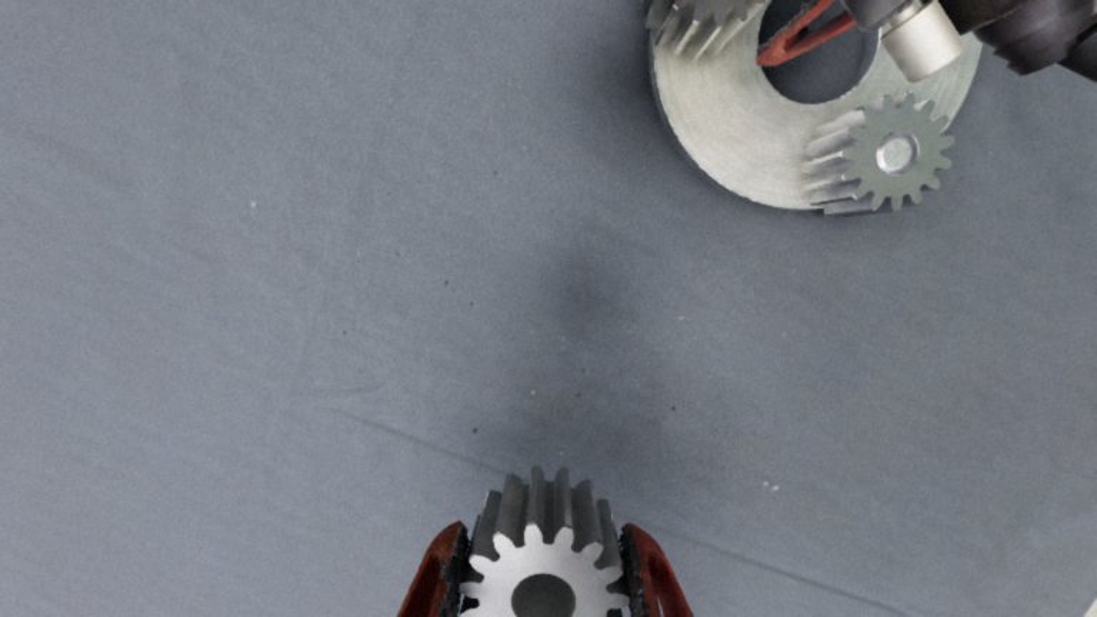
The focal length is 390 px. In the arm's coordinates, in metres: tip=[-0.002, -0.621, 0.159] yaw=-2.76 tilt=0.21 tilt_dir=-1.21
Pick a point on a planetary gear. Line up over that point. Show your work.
Planetary gear: at (853, 164)
Spot straight below the gripper: (545, 418)
Gap right in the image ≈ 0.114 m
Gap up in the image ≈ 0.116 m
Image right, in the arm's axes = (cos(yaw), sin(yaw)) = (cos(-2.76), sin(-2.76)) = (-0.928, -0.372)
Image up, in the arm's axes = (-sin(yaw), cos(yaw)) = (0.372, -0.928)
Move = gap right × image right + gap up × image up = 0.114 × (-0.928, -0.372) + 0.116 × (0.372, -0.928) = (-0.063, -0.150) m
Goal = tip + move = (-0.002, -0.621) + (-0.063, -0.150) = (-0.065, -0.771) m
Distance to move = √((-0.063)² + (-0.150)²) = 0.163 m
Lined up before the move (within 0.02 m)? 0.163 ≥ 0.02, so no
